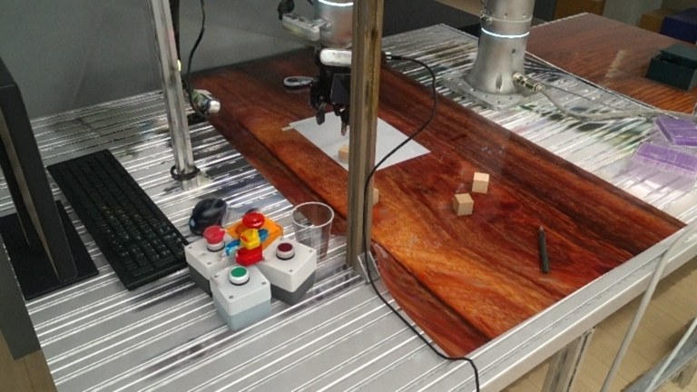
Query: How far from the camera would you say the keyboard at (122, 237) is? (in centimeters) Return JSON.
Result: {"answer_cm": 104.7}
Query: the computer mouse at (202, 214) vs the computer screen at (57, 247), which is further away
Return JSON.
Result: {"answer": "computer mouse"}
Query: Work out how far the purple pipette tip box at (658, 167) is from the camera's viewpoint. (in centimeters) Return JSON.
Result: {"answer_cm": 124.7}
